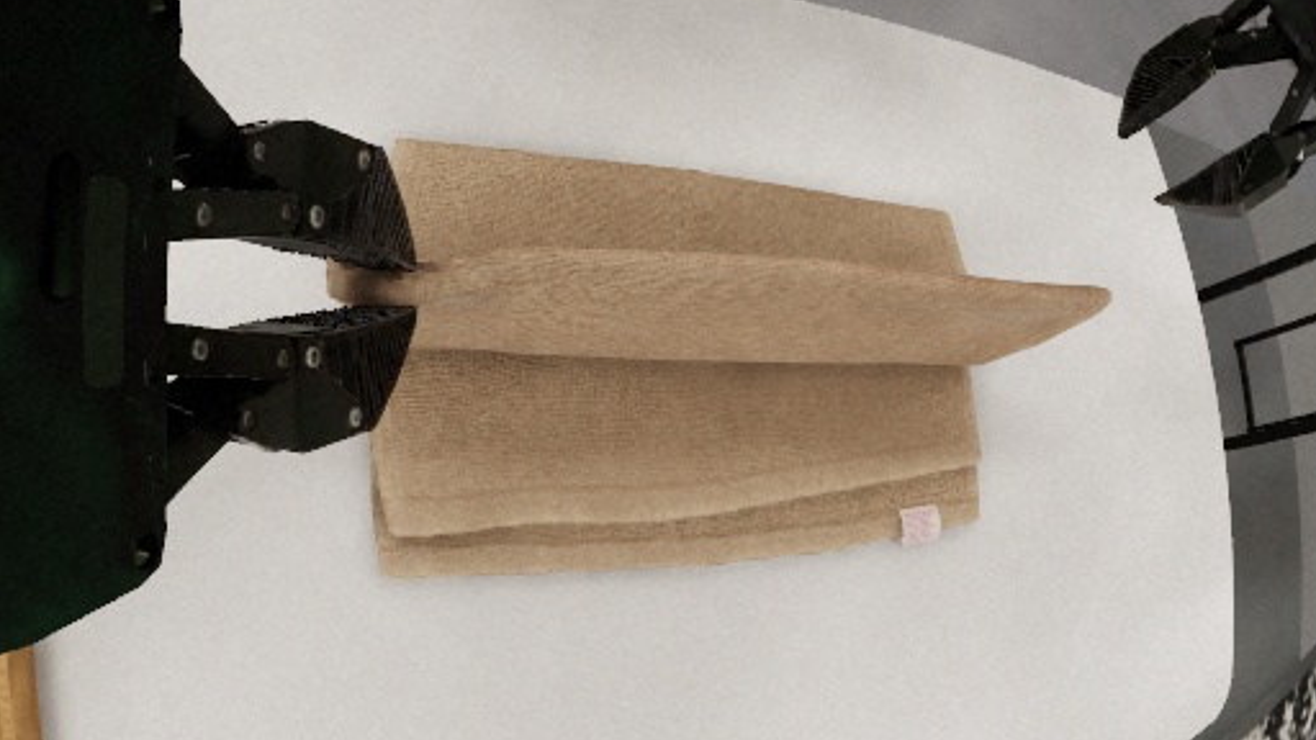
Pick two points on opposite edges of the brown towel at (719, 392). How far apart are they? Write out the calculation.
Physical span ≈ 19.6 cm
Edges: (719, 174), (719, 564)
Span in the image = 564 - 174 = 390 px
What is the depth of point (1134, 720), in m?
0.335
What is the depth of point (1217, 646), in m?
0.375
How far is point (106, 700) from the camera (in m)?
0.214
